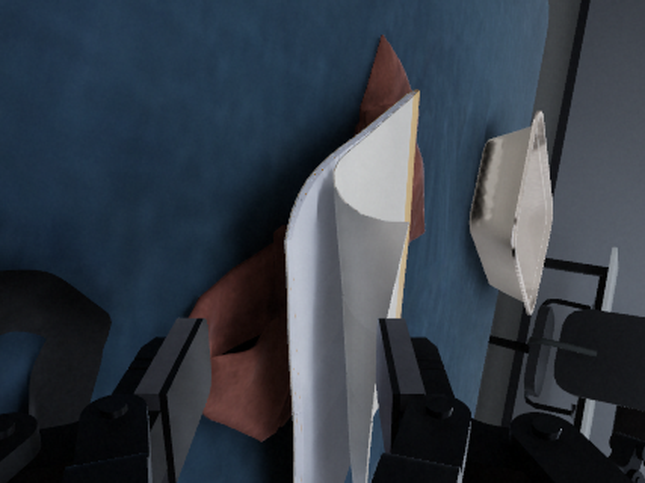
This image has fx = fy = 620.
Which one is more in the foreground, the point at (494, 70) or the point at (405, 426)?
point at (405, 426)

How far would I have to move to get from the point at (494, 70) to the beige container @ (512, 190) in a straight line (millimeters)? Leave out the unit.
113

Does the point at (398, 21) appear closer to the camera than the white paper @ (328, 249) in this picture? Answer yes or no.
No.

